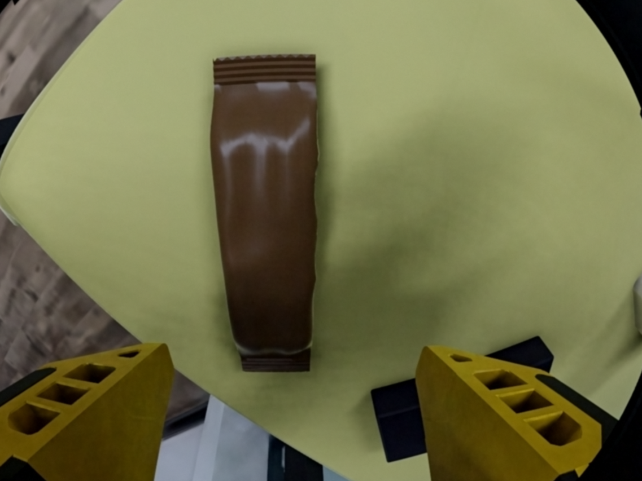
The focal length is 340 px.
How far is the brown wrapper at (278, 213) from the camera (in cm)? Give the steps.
Actual size: about 4.1 cm
Endpoints: (215, 213), (316, 213)
Apparent size = 316 - 215 = 101 px
Depth = focal length * actual size / apparent size = 340 * 4.1 / 101 = 13.8 cm
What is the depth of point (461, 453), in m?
0.065
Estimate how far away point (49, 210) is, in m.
0.161
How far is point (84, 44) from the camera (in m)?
0.118
